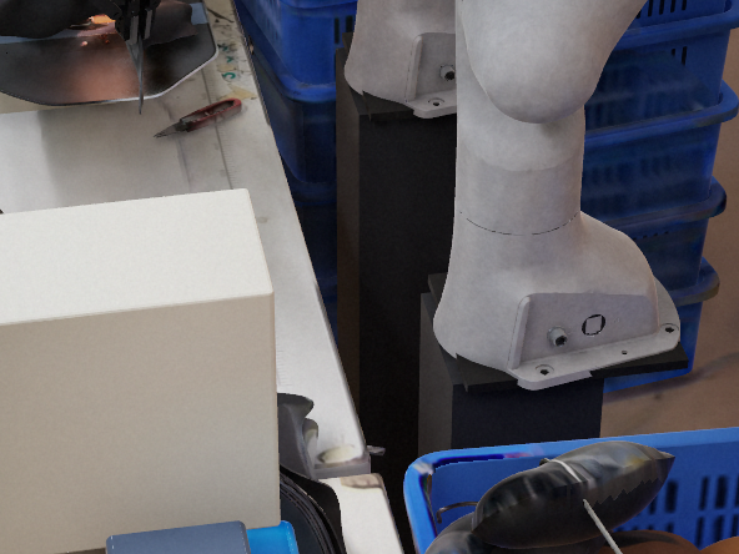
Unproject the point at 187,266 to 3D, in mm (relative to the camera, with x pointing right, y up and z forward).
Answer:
(-111, 7, 1464)

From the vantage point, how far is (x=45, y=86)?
2.19 meters

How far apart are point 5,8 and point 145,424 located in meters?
0.79

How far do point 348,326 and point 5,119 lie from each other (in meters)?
0.49

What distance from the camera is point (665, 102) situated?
9.670ft

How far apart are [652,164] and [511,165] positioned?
39.32 inches

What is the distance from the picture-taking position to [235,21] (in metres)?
2.64

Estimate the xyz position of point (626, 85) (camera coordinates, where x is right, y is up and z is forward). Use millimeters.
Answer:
(312, 233, 2909)

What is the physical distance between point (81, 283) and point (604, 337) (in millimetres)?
792

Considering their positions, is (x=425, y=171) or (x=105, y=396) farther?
(x=425, y=171)

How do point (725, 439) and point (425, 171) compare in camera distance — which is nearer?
point (725, 439)

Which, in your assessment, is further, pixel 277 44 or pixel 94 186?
pixel 277 44

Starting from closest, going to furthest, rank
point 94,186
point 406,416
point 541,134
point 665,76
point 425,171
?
point 541,134 < point 94,186 < point 425,171 < point 406,416 < point 665,76

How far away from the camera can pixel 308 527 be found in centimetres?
185.1

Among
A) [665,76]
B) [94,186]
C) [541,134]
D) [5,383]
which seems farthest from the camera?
[665,76]

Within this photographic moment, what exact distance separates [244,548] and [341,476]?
0.52 m

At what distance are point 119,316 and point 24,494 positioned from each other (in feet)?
0.48

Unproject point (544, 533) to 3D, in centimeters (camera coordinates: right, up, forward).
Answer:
(13.6, -19.9, 185.2)

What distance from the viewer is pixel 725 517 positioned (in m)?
2.10

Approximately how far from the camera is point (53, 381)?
145.1 cm

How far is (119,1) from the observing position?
2070 mm

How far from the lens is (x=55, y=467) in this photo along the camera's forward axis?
1.49 meters

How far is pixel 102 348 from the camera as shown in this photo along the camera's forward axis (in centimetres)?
144.4
